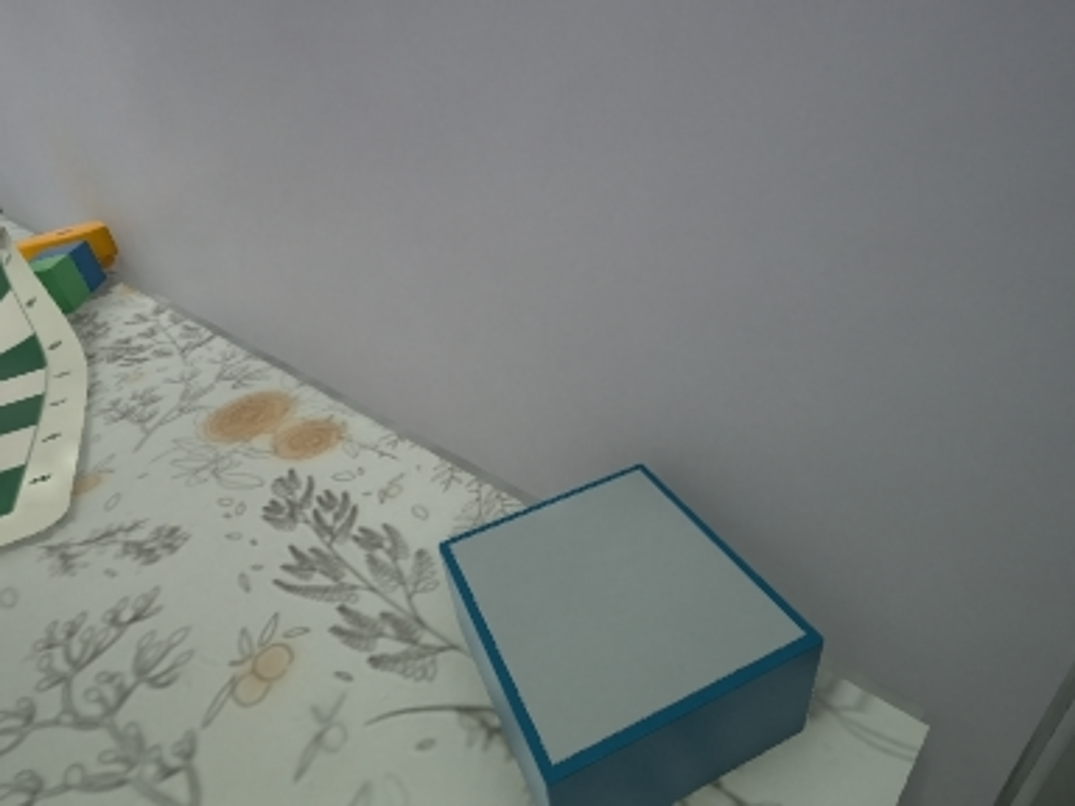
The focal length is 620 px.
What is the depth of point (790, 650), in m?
0.114
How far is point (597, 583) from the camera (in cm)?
13.3
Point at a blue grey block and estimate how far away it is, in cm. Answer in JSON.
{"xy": [650, 619], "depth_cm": 12.3}
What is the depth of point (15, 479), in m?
0.252
